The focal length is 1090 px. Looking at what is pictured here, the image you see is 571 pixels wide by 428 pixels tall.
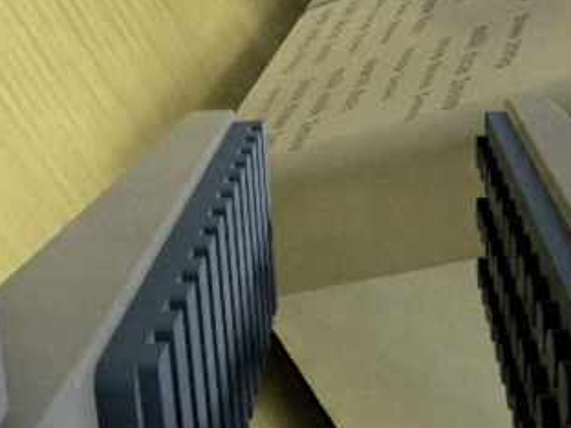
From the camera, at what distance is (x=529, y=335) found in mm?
74

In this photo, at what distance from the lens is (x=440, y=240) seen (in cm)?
20.6

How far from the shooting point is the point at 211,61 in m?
0.27

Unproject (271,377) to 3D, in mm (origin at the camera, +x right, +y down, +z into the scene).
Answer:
(-3, 39, 264)

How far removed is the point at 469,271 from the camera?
209 mm

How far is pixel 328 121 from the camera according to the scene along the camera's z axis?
21.3 cm

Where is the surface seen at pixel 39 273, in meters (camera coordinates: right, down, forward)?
(-0.014, 0.003, 0.064)

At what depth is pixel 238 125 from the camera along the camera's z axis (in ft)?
0.33

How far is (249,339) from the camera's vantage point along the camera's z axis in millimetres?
87

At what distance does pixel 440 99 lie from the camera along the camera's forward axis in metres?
0.20

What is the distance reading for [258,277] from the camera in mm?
94
